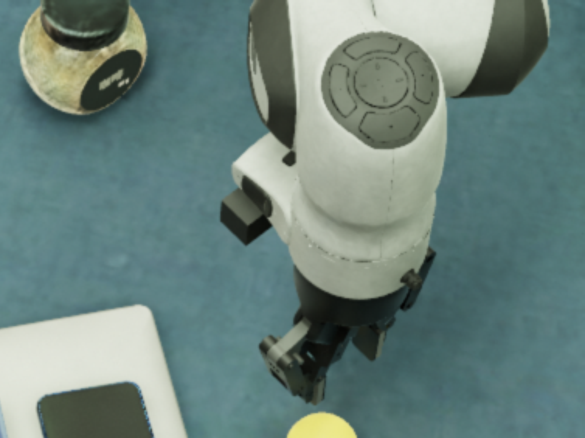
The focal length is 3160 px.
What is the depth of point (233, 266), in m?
2.286
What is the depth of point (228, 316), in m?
2.265
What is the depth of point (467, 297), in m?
2.273
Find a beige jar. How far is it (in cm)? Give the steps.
Location: (103, 81)
Edges: (20, 60), (143, 60)
Size in pixels = 143 - 20 = 123 px
Physical size ~ 9.1 cm
Distance = focal length * physical size / size in pixels = 3160 * 9.1 / 123 = 233.8 cm
